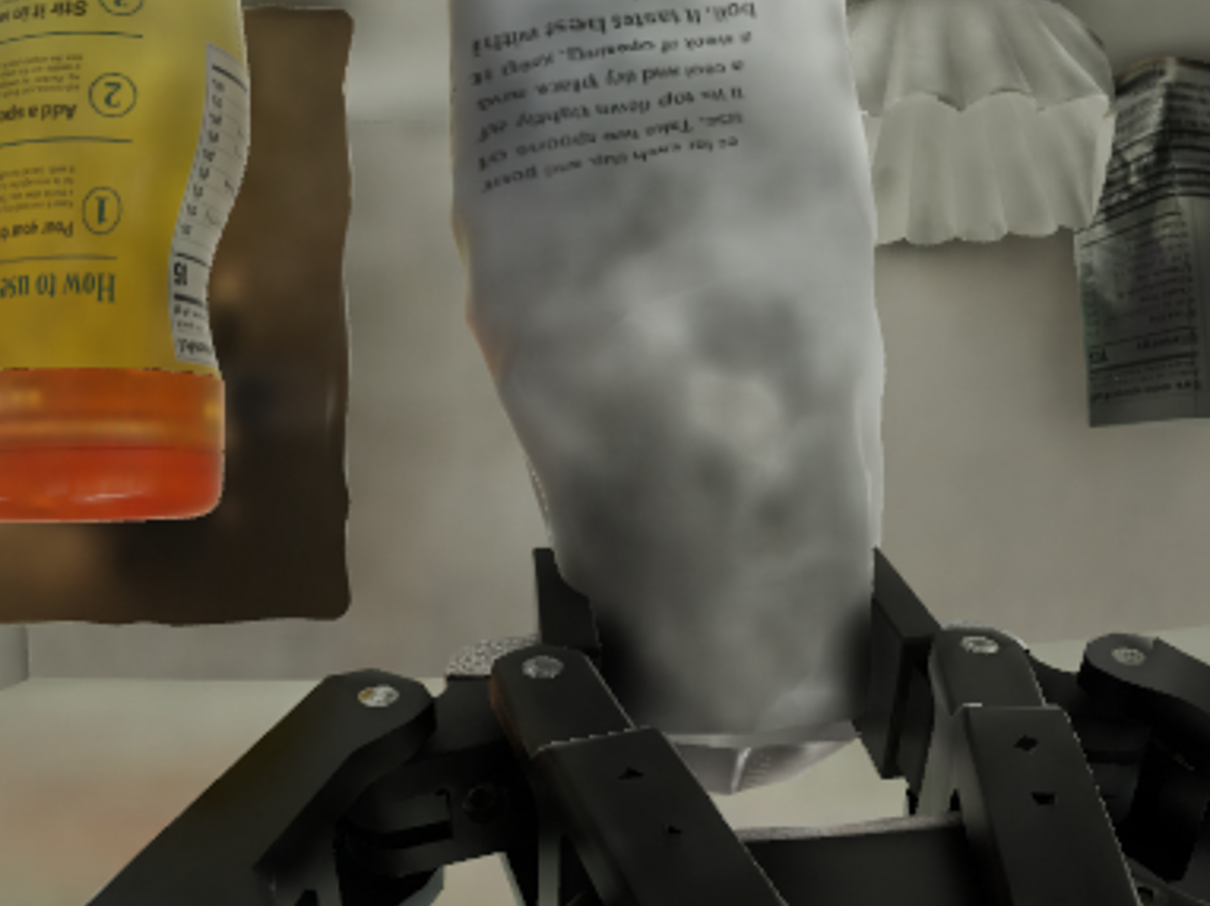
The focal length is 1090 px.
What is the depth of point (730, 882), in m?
0.079
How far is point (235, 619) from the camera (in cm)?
36.5
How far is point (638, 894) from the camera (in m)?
0.078
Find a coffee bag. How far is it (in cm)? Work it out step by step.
Pixel: (660, 251)
Opposite edges: (453, 197), (867, 158)
Span in pixels = √((867 - 453)² + (197 - 158)²) = 416 px
True span ≈ 6.1 cm
Depth = focal length · true span / span in pixels = 1090 · 6.1 / 416 = 16.0 cm
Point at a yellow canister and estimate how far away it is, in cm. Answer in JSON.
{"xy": [87, 144], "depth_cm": 22.5}
